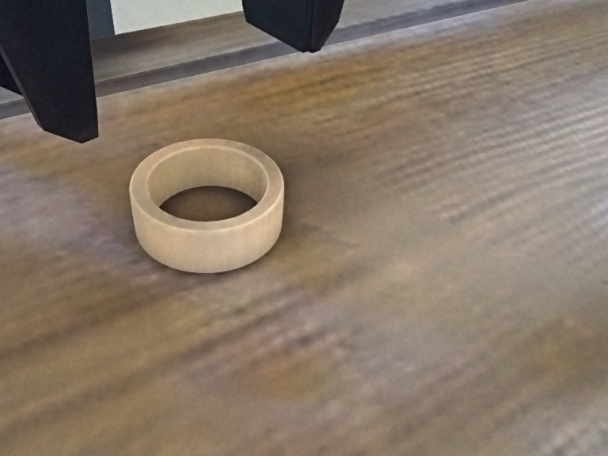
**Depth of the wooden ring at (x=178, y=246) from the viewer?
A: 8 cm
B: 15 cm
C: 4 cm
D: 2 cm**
B

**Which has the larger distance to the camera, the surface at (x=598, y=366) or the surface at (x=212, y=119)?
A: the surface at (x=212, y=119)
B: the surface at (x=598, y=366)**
A

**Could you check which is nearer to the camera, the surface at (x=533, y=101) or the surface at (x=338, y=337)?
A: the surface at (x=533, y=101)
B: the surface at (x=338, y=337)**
B

